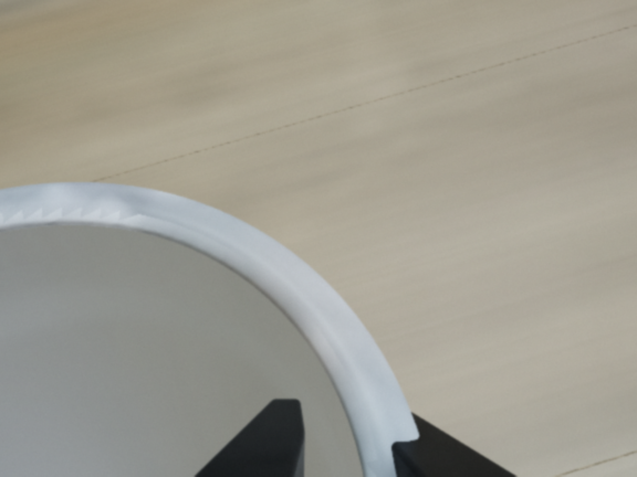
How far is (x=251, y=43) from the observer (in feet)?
1.055

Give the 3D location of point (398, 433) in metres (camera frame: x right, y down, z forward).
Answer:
(0.010, 0.023, 0.088)

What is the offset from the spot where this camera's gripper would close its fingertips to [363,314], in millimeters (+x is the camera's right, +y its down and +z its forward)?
(14, -4, 136)

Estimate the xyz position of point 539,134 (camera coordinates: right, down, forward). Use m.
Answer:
(0.083, -0.039, 0.280)

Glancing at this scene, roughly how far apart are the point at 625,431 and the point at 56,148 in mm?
232

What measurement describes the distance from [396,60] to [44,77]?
0.156 metres

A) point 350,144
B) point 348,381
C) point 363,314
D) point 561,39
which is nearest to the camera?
point 348,381

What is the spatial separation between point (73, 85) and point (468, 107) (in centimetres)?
16.9

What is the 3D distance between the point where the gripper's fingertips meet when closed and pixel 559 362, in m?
0.142

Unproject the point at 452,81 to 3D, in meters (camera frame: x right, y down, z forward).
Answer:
(0.054, -0.064, 0.299)

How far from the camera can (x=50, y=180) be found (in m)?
0.288

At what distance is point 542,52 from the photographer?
0.996 feet

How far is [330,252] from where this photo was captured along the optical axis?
259 millimetres

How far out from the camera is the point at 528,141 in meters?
0.278

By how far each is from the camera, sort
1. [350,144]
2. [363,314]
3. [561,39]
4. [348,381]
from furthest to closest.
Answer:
[561,39]
[350,144]
[363,314]
[348,381]

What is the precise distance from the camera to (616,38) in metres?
0.304

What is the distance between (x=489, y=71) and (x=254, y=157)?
10.1cm

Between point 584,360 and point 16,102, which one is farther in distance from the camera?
point 16,102

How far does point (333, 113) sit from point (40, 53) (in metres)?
0.143

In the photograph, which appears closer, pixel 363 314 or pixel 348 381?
pixel 348 381

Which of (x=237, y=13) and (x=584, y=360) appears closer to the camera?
(x=584, y=360)

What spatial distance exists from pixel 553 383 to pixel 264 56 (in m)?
0.179

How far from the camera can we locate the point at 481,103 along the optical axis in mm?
291

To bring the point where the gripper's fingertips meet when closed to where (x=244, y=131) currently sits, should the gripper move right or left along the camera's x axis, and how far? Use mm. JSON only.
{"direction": "left", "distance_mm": 30}

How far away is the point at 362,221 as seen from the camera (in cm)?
26.5

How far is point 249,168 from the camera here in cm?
28.3

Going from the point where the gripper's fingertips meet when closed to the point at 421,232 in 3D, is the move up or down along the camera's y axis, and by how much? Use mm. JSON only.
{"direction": "up", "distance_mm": 31}
